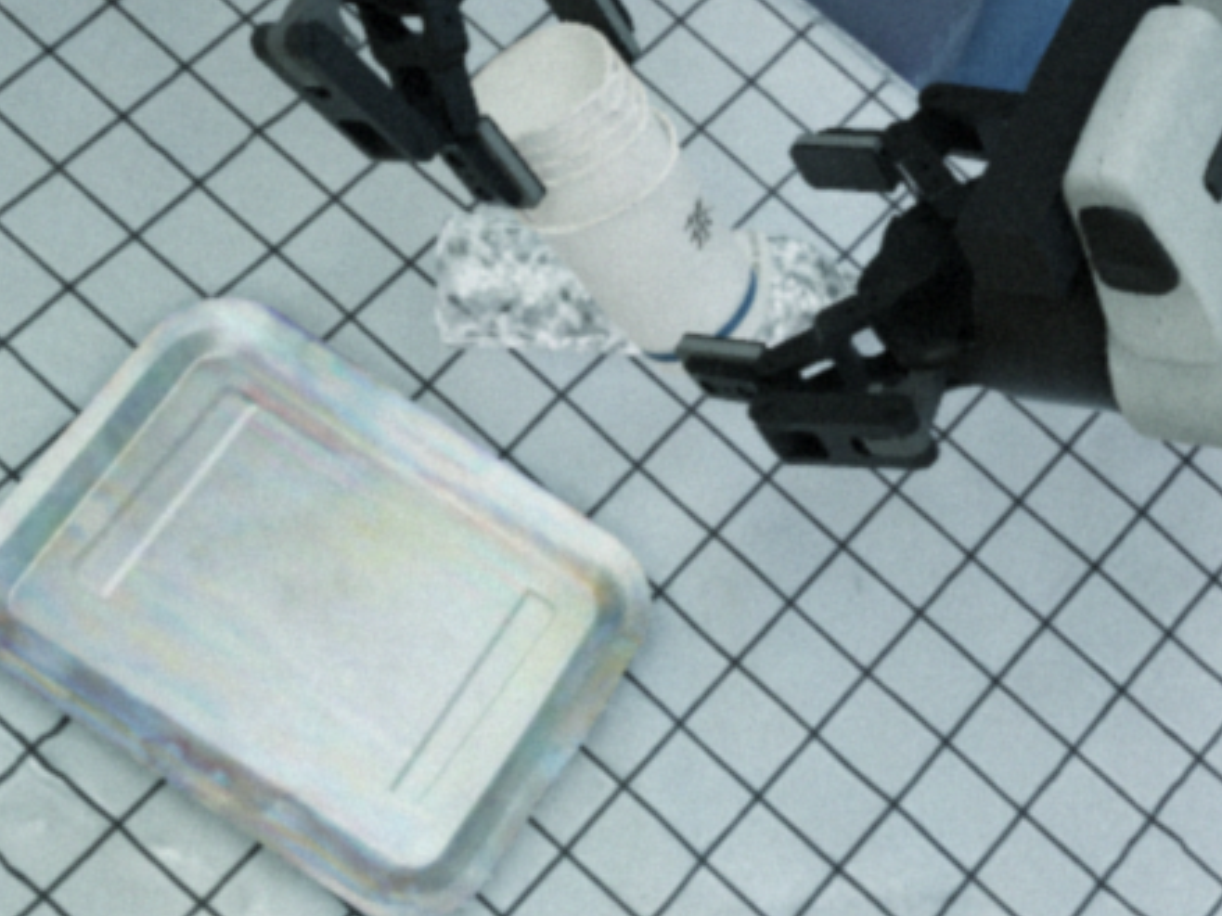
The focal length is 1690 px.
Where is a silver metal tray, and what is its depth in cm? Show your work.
Pixel: (221, 583)
Edges: (60, 437), (559, 771)
Size in pixels = sqrt((559 - 60)**2 + (771 - 437)**2) = 600 px
True size ~ 25.4 cm
Distance from the camera = focal length * true size / size in pixels = 1690 * 25.4 / 600 = 71.5 cm
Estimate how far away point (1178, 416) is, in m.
0.484
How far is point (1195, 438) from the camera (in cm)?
49.3
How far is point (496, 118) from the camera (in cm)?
60.7
